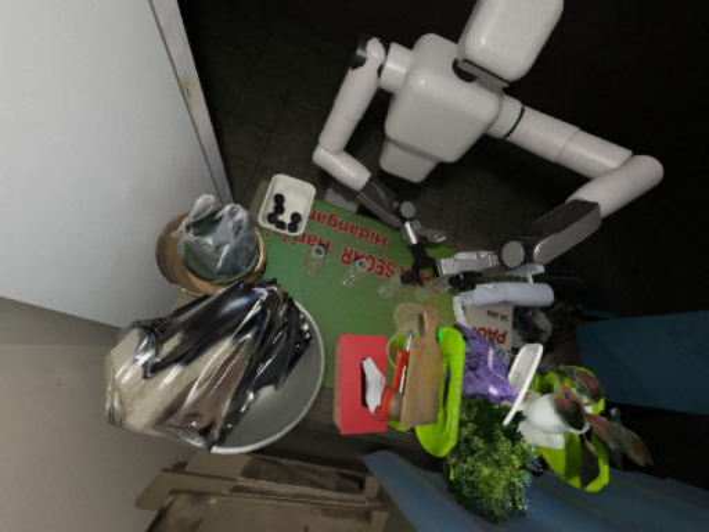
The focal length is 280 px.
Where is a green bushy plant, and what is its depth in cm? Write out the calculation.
Position in the image: (477, 464)
Edges: (450, 452), (530, 472)
Span in the image = √((530 - 450)² + (472 - 452)²) = 82 px
Actual span ≈ 16.9 cm
Depth = focal length × actual span / span in the image = 280 × 16.9 / 82 = 57.7 cm
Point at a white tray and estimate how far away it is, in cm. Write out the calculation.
Position in the image: (303, 196)
Edges: (264, 198), (308, 213)
Span in the image = √((308 - 264)² + (213 - 198)²) = 46 px
Actual span ≈ 16.1 cm
Depth = focal length × actual span / span in the image = 280 × 16.1 / 46 = 98.0 cm
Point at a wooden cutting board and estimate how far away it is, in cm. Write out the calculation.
Position in the image: (425, 383)
Edges: (417, 426), (434, 307)
Span in the image = √((434 - 417)² + (426 - 307)²) = 120 px
Actual span ≈ 26.9 cm
Depth = focal length × actual span / span in the image = 280 × 26.9 / 120 = 62.8 cm
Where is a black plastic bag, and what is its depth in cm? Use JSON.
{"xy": [216, 365], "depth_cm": 42.7}
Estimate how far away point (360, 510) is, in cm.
55.2
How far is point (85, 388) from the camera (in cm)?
51.6
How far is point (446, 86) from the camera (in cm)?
66.8
